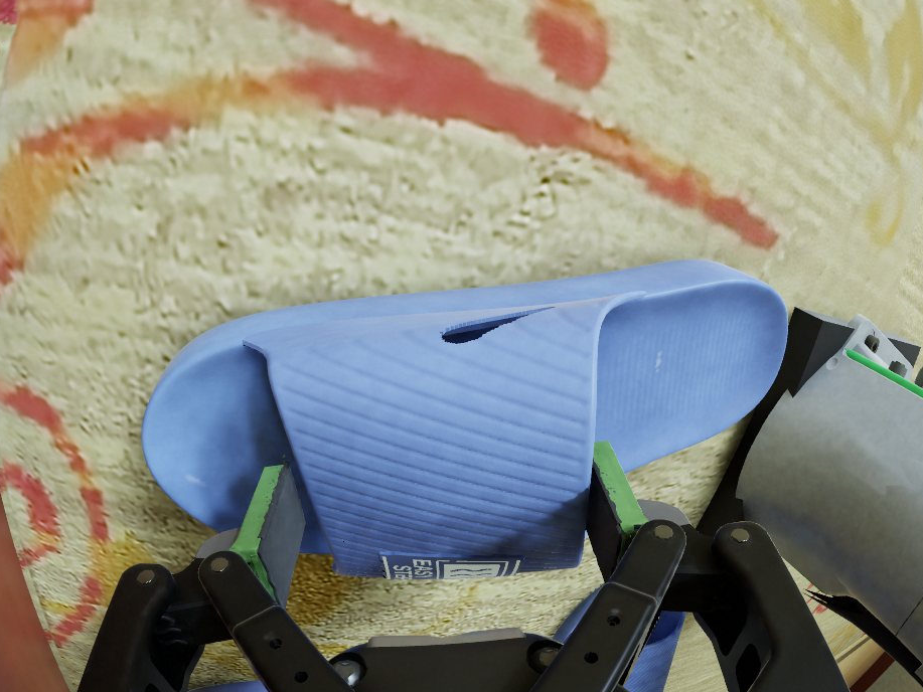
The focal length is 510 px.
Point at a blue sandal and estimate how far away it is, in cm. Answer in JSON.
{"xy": [451, 379], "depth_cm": 13.2}
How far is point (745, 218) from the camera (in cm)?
21.4
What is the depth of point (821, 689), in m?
0.053
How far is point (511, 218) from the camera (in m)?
0.186
